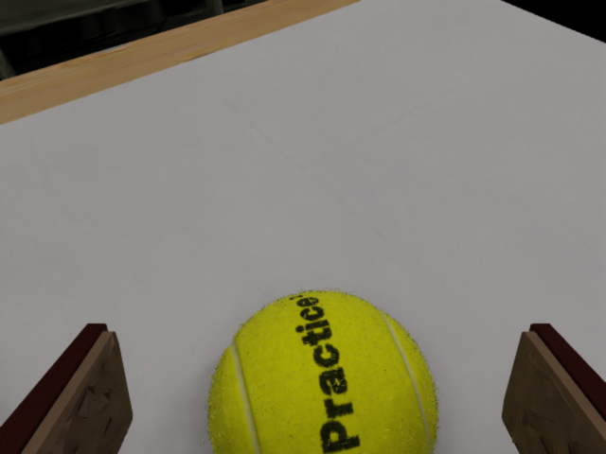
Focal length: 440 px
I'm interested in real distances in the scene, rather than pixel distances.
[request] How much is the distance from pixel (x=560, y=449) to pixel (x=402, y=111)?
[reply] Estimated: 0.249 metres.
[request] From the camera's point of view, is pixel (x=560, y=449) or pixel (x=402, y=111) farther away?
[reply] The farther one is pixel (x=402, y=111).
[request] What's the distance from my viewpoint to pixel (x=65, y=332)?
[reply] About 0.184 metres from the camera.
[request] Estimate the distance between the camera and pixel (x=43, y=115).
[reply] It's about 0.287 metres away.
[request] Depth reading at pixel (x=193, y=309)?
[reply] Roughly 0.191 metres.
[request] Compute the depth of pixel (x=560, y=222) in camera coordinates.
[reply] Looks like 0.224 metres.
